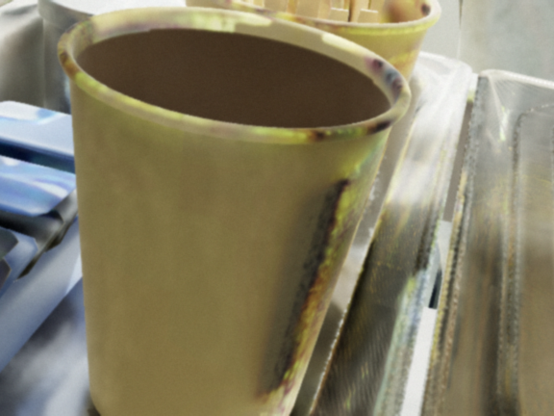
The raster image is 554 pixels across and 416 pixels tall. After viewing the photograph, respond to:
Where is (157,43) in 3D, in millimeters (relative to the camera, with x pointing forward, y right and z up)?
(260, -32, 44)

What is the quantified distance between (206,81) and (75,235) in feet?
0.224

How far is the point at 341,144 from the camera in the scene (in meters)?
0.206

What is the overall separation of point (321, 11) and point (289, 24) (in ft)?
0.238

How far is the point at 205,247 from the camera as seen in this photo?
0.212 metres

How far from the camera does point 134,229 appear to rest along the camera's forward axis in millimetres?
215

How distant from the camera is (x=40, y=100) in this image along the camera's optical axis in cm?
35.5

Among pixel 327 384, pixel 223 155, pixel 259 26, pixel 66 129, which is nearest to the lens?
pixel 327 384

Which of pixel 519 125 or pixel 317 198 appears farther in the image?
pixel 519 125

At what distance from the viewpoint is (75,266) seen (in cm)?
30.7

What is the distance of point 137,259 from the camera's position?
21.9 cm

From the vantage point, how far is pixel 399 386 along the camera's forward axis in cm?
17.8

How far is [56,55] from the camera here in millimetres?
327

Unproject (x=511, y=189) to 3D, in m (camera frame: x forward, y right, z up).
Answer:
(0.263, 0.064, 0.005)

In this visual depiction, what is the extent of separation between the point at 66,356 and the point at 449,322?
12.7cm

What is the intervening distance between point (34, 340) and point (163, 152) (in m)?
0.107

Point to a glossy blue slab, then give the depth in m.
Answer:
(0,175), 0.266 m

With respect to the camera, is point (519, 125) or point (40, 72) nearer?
point (519, 125)
